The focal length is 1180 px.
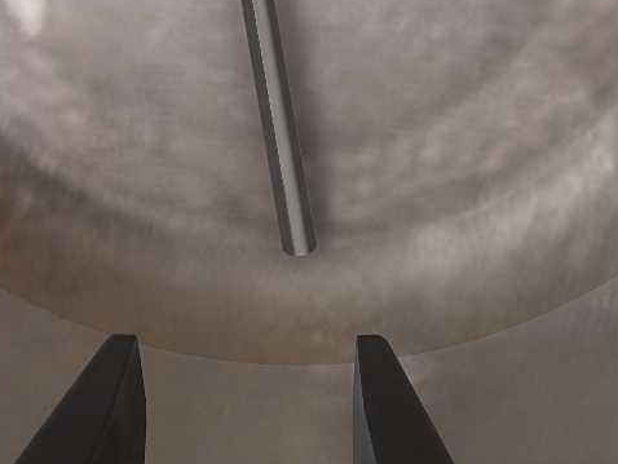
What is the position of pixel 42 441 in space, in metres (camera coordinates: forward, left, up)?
(0.108, 0.025, -0.019)

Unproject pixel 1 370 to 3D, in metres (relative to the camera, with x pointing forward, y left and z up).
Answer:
(0.244, 0.064, -0.029)

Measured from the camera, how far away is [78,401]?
11.5cm

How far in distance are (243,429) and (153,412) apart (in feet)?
0.065

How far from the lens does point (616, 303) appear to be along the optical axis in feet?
0.788

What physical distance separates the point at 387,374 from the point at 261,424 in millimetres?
136

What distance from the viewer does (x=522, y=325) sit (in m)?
0.249

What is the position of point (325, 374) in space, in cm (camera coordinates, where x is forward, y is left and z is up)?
(25.8, -0.4, -3.1)

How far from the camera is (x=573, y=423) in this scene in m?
0.237

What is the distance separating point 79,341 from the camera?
9.94 inches

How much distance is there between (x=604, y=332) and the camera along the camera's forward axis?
24.0 centimetres

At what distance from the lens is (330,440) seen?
0.252m

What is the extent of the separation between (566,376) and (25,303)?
0.115 metres

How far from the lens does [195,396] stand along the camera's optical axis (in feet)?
0.836

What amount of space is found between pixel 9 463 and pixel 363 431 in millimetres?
141

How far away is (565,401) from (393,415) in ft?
0.445

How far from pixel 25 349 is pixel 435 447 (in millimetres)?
157

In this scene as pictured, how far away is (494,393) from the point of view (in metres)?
0.247
